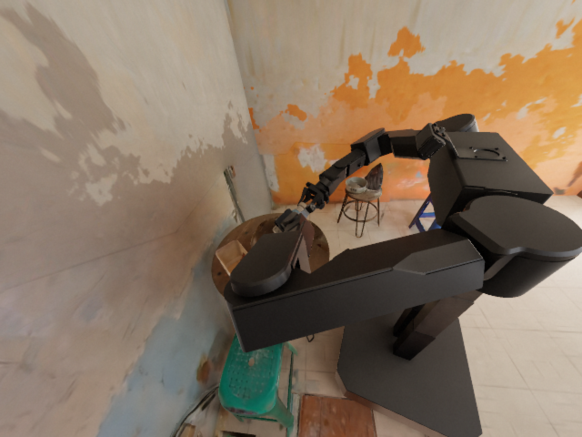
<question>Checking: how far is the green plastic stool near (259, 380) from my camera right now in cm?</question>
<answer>84.2</answer>
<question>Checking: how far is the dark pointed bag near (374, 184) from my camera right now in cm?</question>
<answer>177.8</answer>
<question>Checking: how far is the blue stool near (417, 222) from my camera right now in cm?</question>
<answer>184.5</answer>
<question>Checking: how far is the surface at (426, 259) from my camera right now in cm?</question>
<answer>25.4</answer>
